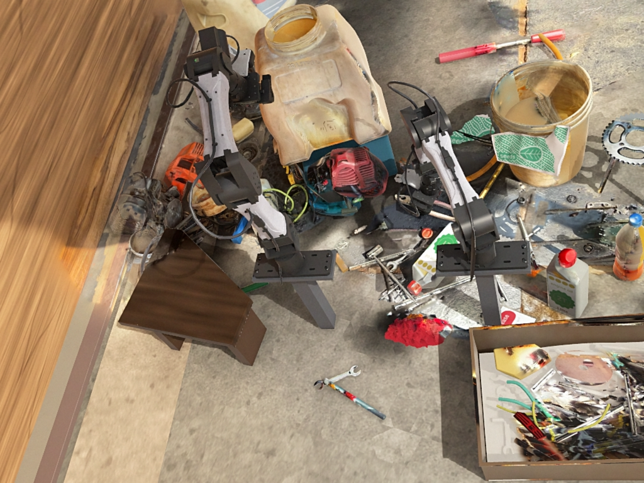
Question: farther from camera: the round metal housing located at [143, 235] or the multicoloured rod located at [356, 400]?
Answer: The round metal housing

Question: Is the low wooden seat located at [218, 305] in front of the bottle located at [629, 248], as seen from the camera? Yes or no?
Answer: No

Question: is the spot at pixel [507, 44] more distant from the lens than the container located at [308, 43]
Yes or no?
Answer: Yes

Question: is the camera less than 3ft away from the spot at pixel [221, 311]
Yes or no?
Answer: No

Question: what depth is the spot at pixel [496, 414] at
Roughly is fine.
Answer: About 5ft

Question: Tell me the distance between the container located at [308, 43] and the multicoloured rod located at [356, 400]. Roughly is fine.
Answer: About 3ft

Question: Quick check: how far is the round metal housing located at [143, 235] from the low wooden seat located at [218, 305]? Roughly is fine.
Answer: About 2ft

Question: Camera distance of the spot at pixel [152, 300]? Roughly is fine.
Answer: About 6ft

